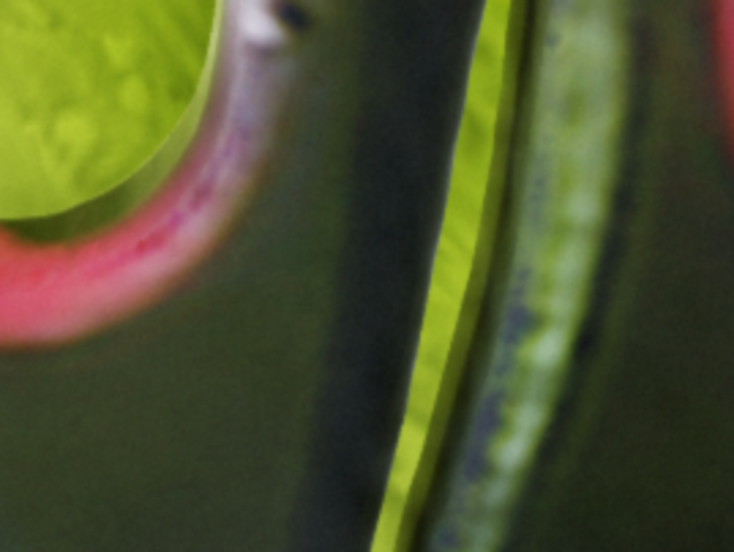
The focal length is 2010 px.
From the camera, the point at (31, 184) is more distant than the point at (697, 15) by 4.0 cm.
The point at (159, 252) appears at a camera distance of 8.5 cm.
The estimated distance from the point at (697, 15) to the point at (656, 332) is 1.5 cm.
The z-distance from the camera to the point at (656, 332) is 8.8 cm.
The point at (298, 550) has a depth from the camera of 9.3 cm.
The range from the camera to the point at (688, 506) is 9.3 cm.
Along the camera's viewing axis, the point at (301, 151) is 8.2 cm out.
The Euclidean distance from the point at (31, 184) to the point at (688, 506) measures 4.7 cm.
